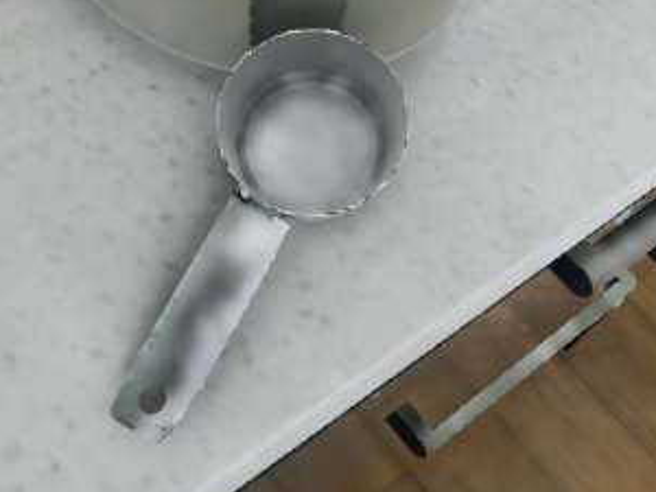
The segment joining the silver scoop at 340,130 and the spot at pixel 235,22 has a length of 46 mm.
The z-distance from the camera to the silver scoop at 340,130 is 333 mm.
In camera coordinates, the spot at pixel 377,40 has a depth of 337 mm.
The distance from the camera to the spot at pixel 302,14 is 314 mm.
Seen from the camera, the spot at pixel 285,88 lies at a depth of 335 mm.
